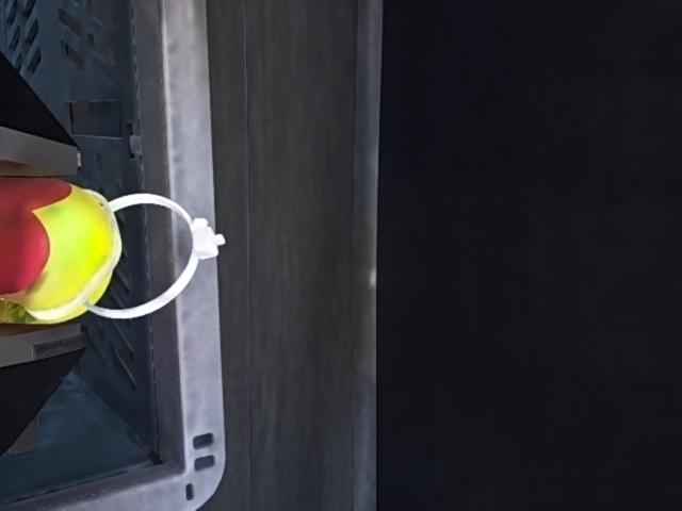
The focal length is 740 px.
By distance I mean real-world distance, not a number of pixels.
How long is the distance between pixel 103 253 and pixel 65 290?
0.01 m

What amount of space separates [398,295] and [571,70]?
0.14m

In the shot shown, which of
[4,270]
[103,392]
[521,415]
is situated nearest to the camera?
[4,270]

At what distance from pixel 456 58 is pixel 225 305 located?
0.496 ft

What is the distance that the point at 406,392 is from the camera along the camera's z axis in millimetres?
376

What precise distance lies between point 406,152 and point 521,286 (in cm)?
9.2

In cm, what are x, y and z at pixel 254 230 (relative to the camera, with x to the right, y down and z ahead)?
(-4.0, -1.2, 34.2)

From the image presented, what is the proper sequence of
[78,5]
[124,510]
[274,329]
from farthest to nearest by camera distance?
[274,329]
[78,5]
[124,510]

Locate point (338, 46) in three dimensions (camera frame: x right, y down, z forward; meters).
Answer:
(-0.001, -0.100, 0.355)

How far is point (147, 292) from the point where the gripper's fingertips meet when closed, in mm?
29

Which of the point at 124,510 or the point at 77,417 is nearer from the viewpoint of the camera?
the point at 124,510

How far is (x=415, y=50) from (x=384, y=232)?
0.297ft

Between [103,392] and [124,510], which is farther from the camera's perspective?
[103,392]

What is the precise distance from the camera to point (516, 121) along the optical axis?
0.991ft

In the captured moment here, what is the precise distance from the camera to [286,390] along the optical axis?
1.195ft

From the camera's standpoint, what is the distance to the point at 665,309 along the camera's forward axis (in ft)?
0.83

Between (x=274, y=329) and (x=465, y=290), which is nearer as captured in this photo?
(x=465, y=290)

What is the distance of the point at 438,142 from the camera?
0.34m

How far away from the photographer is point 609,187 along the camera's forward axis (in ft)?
0.88

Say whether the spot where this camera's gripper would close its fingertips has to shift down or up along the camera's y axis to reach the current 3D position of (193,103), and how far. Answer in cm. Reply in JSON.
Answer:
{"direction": "up", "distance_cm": 3.1}

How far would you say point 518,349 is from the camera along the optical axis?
311 millimetres

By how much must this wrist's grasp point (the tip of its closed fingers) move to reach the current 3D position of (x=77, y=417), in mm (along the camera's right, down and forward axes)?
(1, 44, 32)

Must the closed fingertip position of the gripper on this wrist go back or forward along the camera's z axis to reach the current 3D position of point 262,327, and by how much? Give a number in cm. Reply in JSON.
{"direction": "forward", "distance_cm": 18.7}

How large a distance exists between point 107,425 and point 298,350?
0.585 feet

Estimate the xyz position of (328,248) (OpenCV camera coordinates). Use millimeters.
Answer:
(-6, -3, 368)

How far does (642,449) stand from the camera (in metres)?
0.27

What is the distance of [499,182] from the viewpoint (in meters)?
0.31
